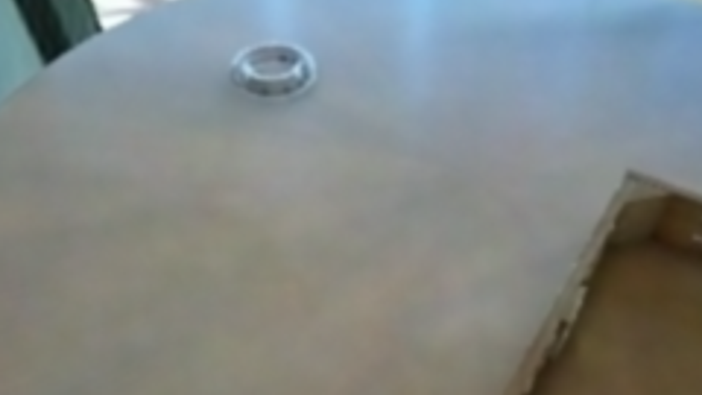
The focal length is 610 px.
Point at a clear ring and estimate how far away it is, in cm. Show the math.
Location: (279, 54)
Endpoints: (231, 71), (315, 71)
Span in pixels = 315 - 231 = 84 px
Real span ≈ 8.0 cm
Depth = focal length * real span / span in pixels = 610 * 8.0 / 84 = 58.1 cm
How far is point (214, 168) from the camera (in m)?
0.52
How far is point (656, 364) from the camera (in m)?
0.40
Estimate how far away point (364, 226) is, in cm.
48.3
